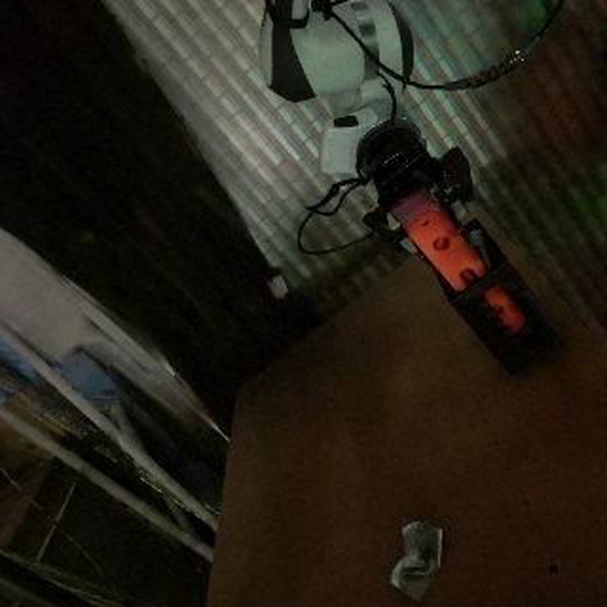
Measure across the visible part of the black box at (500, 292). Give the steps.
Actual size ≈ 7.7 cm
Edges: (464, 320), (521, 277)
Size in the image = √((521 − 464)² + (320 − 277)²) = 71 px
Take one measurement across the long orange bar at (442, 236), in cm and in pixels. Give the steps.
Actual size ≈ 4.1 cm
Edges: (423, 251), (454, 227)
Size in the image = √((454 − 423)² + (251 − 227)²) = 39 px
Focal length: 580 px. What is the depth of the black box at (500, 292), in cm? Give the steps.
Depth = focal length × actual size / size in the image = 580 × 7.7 / 71 = 62.9 cm
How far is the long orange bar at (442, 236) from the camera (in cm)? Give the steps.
Depth = focal length × actual size / size in the image = 580 × 4.1 / 39 = 61.0 cm
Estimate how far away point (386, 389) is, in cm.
84.3
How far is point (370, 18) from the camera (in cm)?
66.9
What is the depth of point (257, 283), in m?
1.29
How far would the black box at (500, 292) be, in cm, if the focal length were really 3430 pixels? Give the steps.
Depth = focal length × actual size / size in the image = 3430 × 7.7 / 71 = 372.0 cm
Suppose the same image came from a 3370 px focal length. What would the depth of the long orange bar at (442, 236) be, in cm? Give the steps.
Depth = focal length × actual size / size in the image = 3370 × 4.1 / 39 = 354.3 cm
